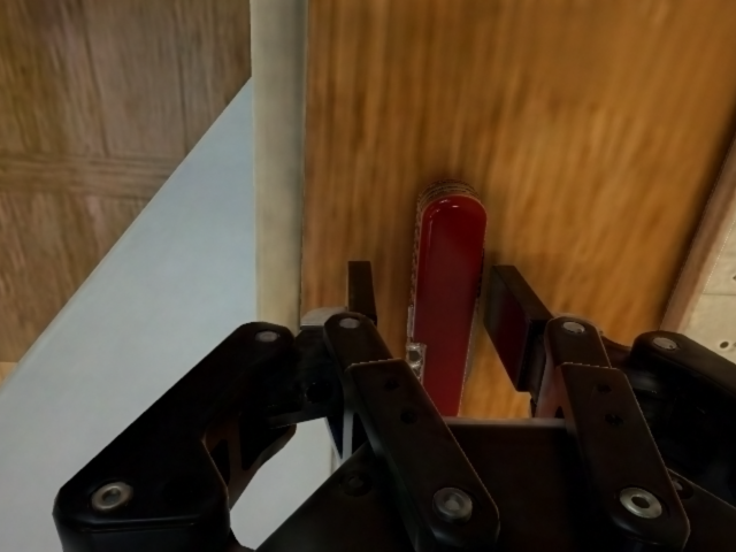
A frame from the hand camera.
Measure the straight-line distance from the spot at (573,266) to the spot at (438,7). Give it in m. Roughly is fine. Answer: I'd say 0.09 meters.
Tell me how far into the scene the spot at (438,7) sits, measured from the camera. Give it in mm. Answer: Its depth is about 141 millimeters.
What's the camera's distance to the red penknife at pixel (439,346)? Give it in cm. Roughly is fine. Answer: That's 17 centimeters.
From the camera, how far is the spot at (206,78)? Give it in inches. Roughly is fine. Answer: It's roughly 33 inches from the lens.
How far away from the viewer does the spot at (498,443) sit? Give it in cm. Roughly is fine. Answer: I'd estimate 9 centimeters.
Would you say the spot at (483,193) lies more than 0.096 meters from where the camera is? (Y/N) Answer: Y
